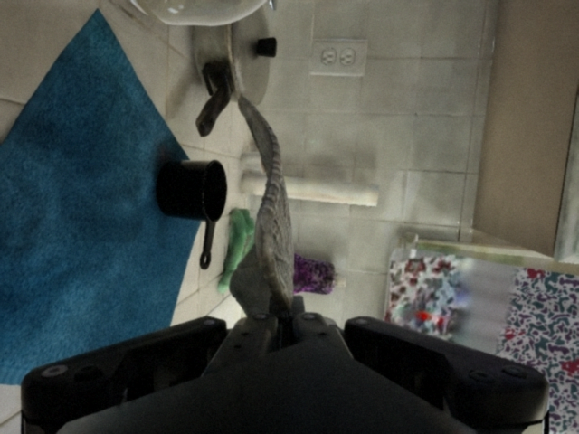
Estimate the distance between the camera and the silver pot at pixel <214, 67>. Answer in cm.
45.0cm.
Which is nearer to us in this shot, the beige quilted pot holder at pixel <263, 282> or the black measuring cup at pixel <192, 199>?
The beige quilted pot holder.
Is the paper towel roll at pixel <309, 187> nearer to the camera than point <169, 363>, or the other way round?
Point <169, 363>.
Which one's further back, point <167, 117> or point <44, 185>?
Point <167, 117>.
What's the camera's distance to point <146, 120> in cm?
37.1cm.
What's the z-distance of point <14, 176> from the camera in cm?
22.9cm.
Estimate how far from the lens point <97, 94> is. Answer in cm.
29.8cm.
